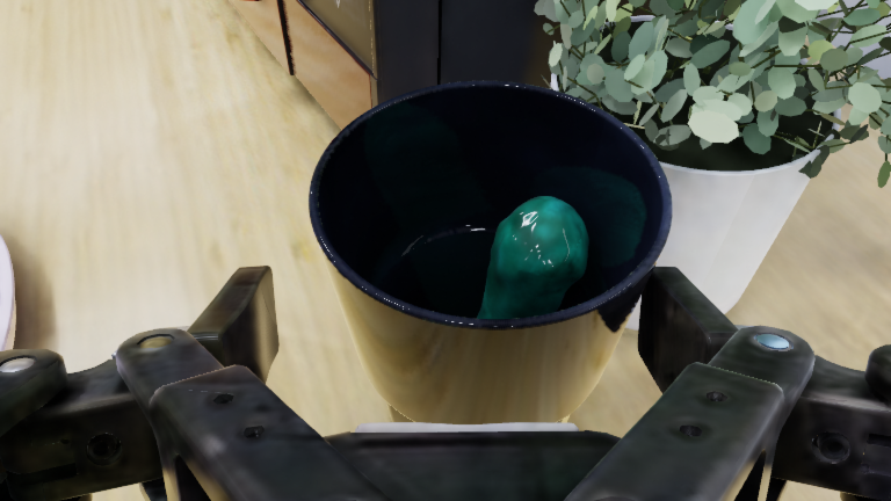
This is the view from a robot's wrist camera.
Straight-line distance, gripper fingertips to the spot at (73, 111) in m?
Estimated at 0.322 meters.
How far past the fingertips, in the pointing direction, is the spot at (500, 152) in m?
I'd say 0.029 meters.
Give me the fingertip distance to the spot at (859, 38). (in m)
0.126 meters from the fingertips.
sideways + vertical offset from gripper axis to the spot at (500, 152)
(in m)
Go 0.012 meters to the right and 0.028 meters up.
